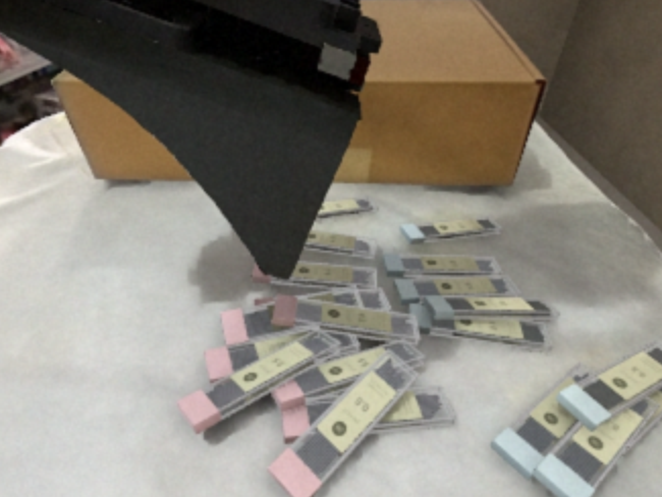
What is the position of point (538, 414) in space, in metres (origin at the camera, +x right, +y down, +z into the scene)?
(0.091, 0.073, 0.191)

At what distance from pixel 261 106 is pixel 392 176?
25.3 cm

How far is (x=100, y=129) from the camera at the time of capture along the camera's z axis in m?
0.35

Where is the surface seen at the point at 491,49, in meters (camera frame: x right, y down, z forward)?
(0.131, -0.161, 0.366)

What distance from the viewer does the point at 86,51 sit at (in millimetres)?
117

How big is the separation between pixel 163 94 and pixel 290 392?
0.405 feet

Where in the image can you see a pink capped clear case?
[225,390]

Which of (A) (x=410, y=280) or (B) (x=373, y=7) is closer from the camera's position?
(A) (x=410, y=280)

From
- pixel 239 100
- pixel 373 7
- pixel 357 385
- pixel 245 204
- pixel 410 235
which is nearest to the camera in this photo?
pixel 239 100

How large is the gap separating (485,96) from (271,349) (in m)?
0.24

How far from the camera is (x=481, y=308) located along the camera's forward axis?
0.778 feet

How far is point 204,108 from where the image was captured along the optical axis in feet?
0.41

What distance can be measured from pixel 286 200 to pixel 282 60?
0.04 meters

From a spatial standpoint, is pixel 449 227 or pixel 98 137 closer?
pixel 449 227

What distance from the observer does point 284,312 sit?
0.21 m

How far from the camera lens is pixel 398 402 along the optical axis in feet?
0.62

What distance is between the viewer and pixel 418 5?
486 mm

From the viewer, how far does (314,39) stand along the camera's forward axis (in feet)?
0.38

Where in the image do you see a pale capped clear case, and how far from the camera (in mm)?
[573, 481], 161 mm
